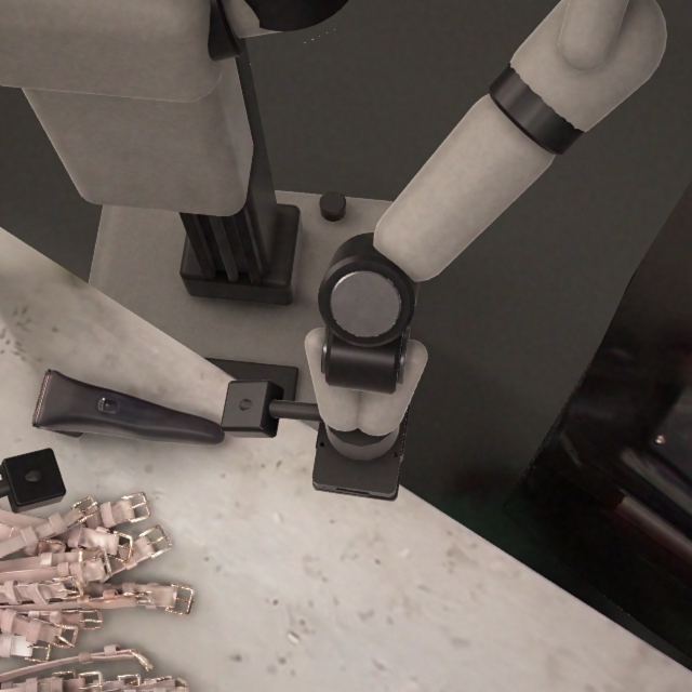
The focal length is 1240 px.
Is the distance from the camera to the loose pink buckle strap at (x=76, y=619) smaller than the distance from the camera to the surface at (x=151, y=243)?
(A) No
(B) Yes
(B)
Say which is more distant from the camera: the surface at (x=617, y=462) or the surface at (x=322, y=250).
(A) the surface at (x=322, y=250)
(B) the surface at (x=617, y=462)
(A)
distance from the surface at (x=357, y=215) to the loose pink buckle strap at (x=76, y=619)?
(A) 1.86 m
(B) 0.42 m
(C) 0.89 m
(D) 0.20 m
(C)
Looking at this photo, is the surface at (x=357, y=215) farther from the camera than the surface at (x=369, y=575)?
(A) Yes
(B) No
(A)
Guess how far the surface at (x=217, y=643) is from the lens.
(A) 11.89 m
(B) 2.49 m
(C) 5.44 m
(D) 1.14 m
(D)
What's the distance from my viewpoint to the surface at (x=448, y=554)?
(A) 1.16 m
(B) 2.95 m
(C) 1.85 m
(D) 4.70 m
(A)
